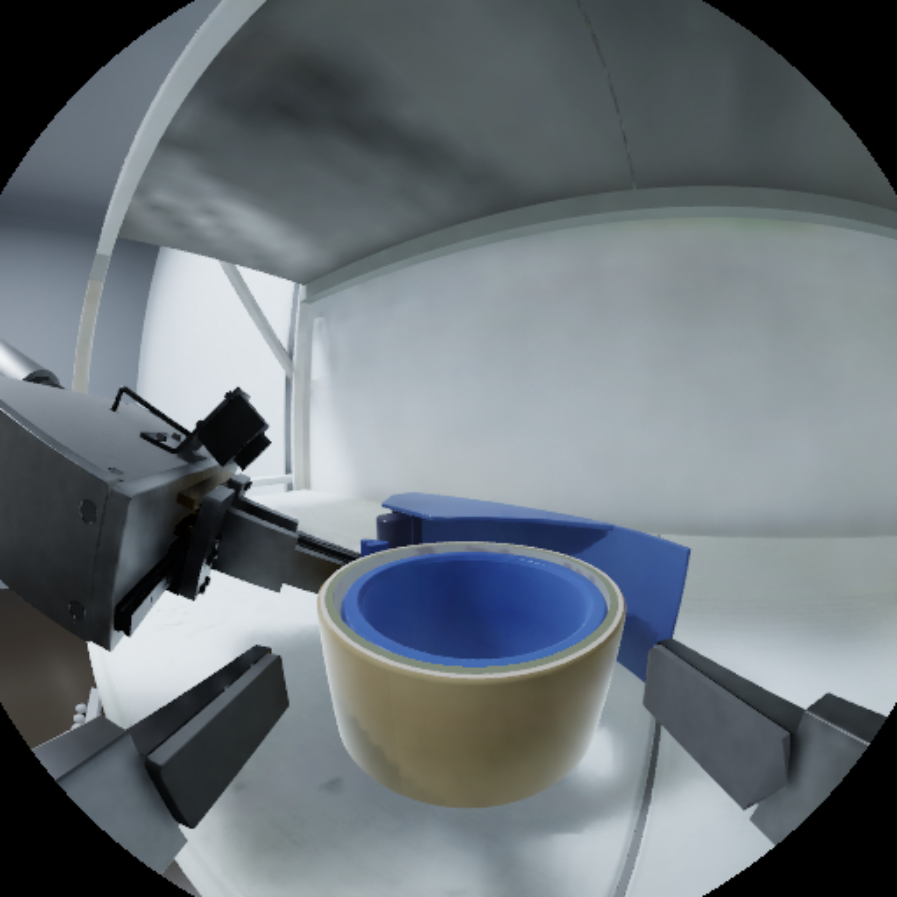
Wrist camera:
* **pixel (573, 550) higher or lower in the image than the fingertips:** higher
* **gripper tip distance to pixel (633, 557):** 8 centimetres
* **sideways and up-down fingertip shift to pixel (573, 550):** right 5 centimetres, up 2 centimetres
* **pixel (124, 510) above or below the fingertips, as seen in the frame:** above
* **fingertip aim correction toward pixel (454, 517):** left 0 centimetres, up 3 centimetres
